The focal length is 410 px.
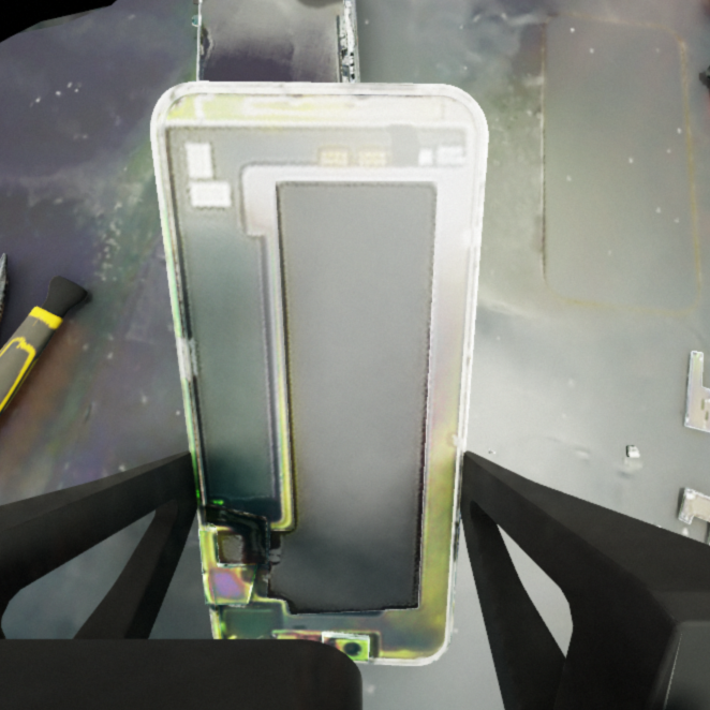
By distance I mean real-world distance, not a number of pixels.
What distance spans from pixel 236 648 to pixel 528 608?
75 mm

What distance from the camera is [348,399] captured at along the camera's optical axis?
0.108 m

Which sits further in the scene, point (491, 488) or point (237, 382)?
point (237, 382)

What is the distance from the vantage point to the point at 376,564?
0.121 meters

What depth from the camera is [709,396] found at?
187 millimetres

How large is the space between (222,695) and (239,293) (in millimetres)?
84

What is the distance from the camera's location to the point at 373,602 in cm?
12.4

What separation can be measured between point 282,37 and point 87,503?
0.749ft

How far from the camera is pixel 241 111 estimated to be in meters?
0.093

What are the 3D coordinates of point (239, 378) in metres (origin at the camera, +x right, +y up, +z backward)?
(-0.030, -0.006, -0.109)

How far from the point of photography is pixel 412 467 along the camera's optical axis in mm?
112

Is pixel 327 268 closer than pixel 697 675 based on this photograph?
No

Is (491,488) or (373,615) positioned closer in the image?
(491,488)

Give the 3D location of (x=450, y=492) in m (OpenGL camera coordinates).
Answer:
(0.027, -0.039, -0.114)

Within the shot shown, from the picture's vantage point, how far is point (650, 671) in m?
0.041

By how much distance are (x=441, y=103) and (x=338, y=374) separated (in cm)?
6.7

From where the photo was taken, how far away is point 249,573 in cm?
12.2
